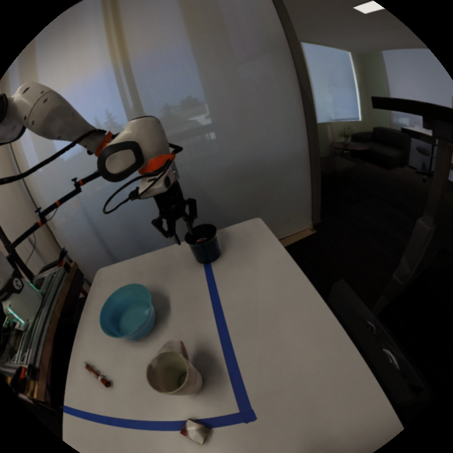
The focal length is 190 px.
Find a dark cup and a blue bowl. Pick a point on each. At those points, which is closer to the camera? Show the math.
Dark cup: at (202, 251), depth ≈ 55.0 cm
Blue bowl: at (138, 315), depth ≈ 45.2 cm
Compare the depths: 45.2 < 55.0
Answer: blue bowl
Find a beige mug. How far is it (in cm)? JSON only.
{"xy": [166, 372], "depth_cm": 27.2}
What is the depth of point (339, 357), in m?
0.255
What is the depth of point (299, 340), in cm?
31.8
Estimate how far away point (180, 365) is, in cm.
29.4
